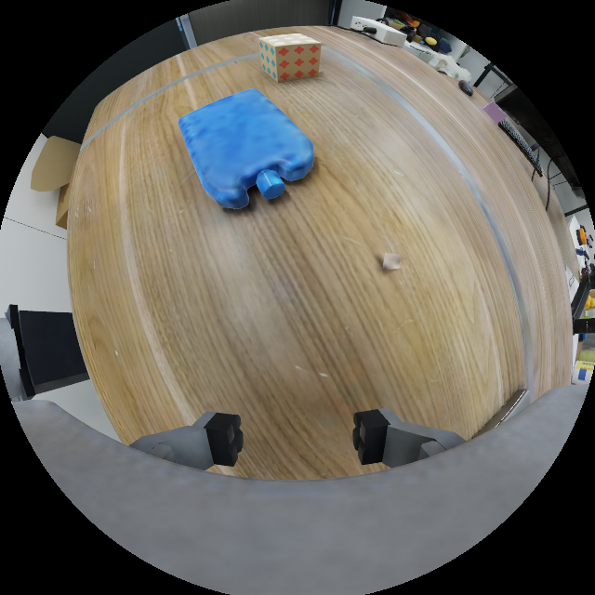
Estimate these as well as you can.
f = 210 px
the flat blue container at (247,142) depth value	5.0 inches.
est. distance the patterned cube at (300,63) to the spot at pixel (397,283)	10.8 inches.
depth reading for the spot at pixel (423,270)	5.7 inches.
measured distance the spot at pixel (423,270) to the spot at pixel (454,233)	2.3 inches.
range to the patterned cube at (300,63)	5.3 inches.
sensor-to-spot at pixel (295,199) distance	5.8 inches.
